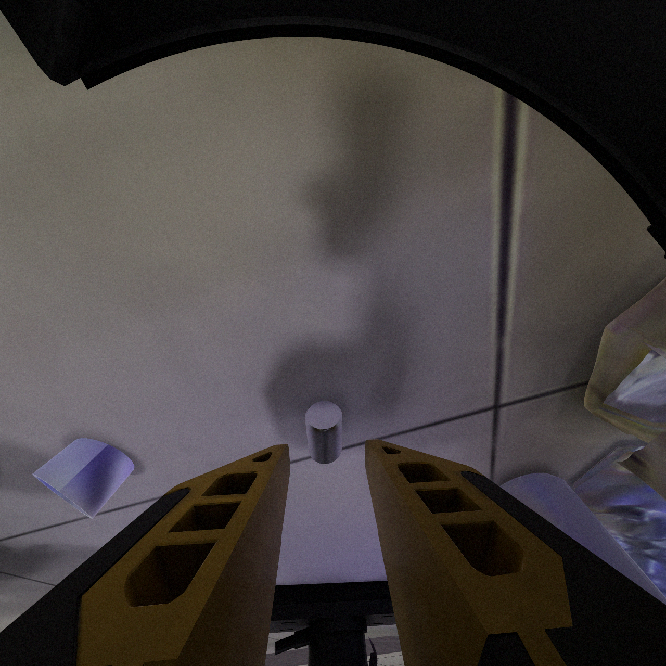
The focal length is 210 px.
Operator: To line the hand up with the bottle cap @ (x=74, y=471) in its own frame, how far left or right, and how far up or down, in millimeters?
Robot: Left 111 millimeters; down 13 millimeters.
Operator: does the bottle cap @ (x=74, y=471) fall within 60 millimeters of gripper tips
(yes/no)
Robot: No.
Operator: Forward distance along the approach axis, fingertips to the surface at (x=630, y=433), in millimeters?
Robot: 16 millimeters.
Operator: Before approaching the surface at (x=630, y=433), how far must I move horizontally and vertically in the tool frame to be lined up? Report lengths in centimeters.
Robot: Right 16.2 centimeters; down 1.1 centimeters.
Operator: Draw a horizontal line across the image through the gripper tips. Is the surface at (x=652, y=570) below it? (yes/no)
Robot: Yes.
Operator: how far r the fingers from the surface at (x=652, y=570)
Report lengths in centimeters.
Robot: 31.8 centimeters.
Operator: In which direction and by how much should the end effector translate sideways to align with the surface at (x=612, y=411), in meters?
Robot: Right 0.155 meters.
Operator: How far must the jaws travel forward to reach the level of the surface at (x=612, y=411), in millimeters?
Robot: 21 millimeters.
